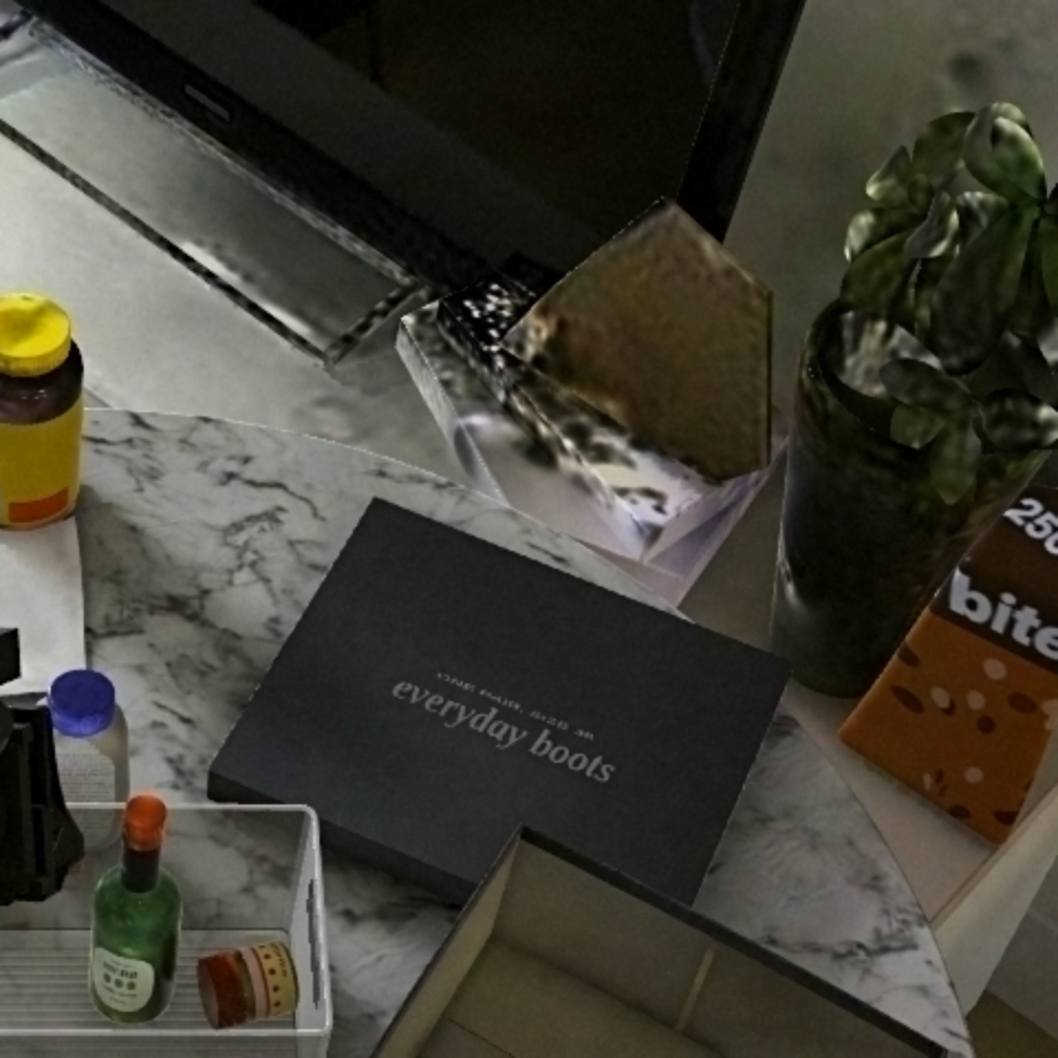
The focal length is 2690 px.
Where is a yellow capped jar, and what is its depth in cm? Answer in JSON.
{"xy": [18, 413], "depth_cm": 173.6}
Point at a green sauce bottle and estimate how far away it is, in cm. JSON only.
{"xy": [137, 995], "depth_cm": 154.4}
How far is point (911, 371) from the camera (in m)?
1.763
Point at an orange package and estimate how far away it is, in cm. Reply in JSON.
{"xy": [924, 715], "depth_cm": 186.5}
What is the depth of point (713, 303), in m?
1.913
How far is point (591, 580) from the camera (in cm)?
185.2
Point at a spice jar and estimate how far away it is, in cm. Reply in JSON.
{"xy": [252, 988], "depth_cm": 155.3}
